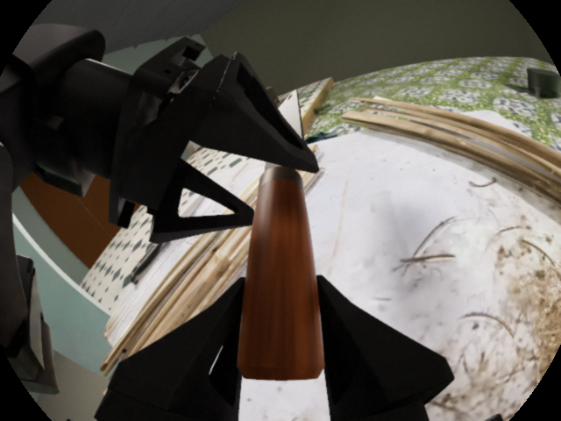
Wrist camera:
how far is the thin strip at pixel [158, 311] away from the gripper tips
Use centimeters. 24.7 centimetres
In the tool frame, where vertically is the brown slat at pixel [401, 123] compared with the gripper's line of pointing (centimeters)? 9.0 centimetres up
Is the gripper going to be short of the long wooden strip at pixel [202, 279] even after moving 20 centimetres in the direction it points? no
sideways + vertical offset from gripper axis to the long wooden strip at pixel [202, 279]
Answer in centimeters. 10.1 centimetres to the left / 10.8 centimetres down
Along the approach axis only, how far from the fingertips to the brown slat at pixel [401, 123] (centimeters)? 27.0 centimetres
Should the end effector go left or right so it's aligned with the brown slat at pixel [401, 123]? right
